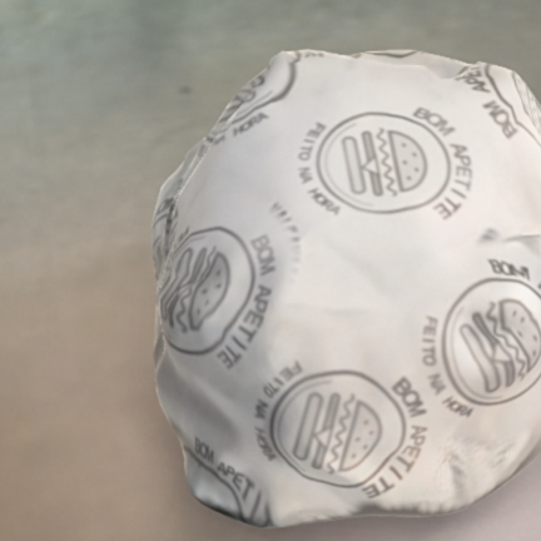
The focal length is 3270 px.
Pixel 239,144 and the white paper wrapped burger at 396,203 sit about 0.049 metres from each other.
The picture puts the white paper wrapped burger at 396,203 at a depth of 0.847 metres.
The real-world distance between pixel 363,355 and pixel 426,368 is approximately 0.016 metres.
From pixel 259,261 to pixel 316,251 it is 0.015 metres.
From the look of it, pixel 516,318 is 0.838 metres from the camera.
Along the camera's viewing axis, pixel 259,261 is 0.840 metres out.
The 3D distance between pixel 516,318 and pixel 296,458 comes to 0.067 metres.
